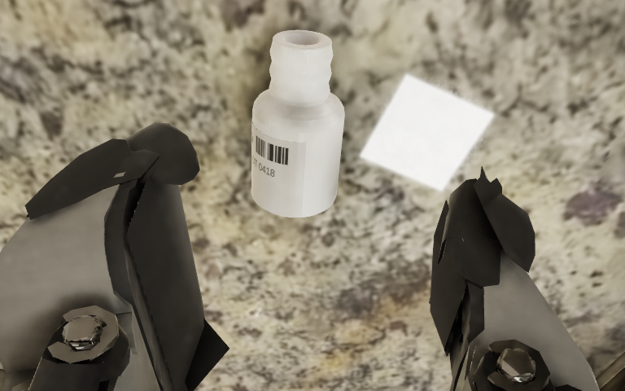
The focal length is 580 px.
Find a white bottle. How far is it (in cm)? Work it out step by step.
Location: (299, 137)
Opposite edges: (251, 151), (340, 156)
Apparent span = √((340 − 251)² + (156 − 151)²) = 89 px
Actual span ≈ 3.1 cm
Depth = focal length × actual span / apparent span = 580 × 3.1 / 89 = 20.2 cm
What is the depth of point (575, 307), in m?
0.272
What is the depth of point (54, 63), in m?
0.214
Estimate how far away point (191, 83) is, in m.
0.217
